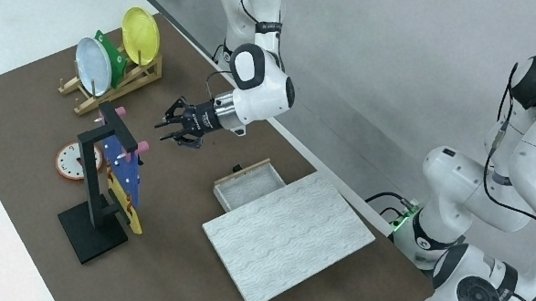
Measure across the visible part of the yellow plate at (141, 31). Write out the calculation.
Actual size ≈ 18.6 cm
Edges: (137, 6), (144, 65)
Size in pixels = √((144 − 137)² + (65 − 6)²) = 59 px
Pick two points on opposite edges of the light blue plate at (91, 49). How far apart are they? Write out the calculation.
Actual size ≈ 18.3 cm
Edges: (88, 36), (99, 95)
Size in pixels = √((99 − 88)² + (95 − 36)²) = 60 px
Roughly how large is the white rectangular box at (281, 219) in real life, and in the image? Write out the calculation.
Actual size ≈ 34.3 cm
Edges: (250, 166), (313, 274)
Size in pixels = √((313 − 250)² + (274 − 166)²) = 125 px
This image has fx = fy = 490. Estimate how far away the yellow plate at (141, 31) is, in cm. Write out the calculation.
Distance from the camera = focal length × actual size / size in pixels = 490 × 18.6 / 59 = 154.5 cm
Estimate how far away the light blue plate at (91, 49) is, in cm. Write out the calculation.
Distance from the camera = focal length × actual size / size in pixels = 490 × 18.3 / 60 = 149.4 cm
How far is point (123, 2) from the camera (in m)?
1.889
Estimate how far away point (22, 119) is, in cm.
148.5
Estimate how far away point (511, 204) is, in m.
1.103
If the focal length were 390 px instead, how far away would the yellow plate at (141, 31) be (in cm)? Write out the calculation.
Distance from the camera = focal length × actual size / size in pixels = 390 × 18.6 / 59 = 122.9 cm
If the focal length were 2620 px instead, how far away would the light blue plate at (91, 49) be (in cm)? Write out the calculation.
Distance from the camera = focal length × actual size / size in pixels = 2620 × 18.3 / 60 = 799.1 cm
